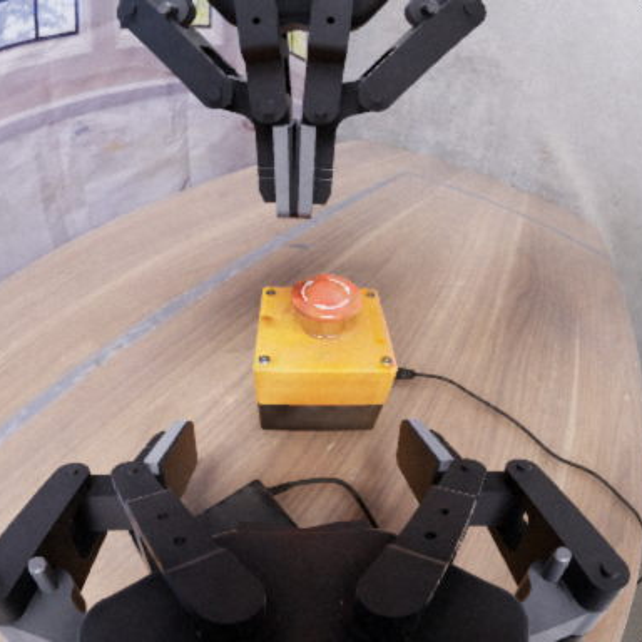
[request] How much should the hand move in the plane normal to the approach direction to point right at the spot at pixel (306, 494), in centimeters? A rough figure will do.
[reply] 1 centimeter to the right / 6 centimeters down
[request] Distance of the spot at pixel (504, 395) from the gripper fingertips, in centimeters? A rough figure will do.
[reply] approximately 19 centimeters
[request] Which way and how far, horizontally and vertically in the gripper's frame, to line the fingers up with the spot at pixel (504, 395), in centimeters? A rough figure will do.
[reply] 17 centimeters to the right / 2 centimeters down
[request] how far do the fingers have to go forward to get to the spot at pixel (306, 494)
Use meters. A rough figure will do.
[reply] approximately 0.03 meters
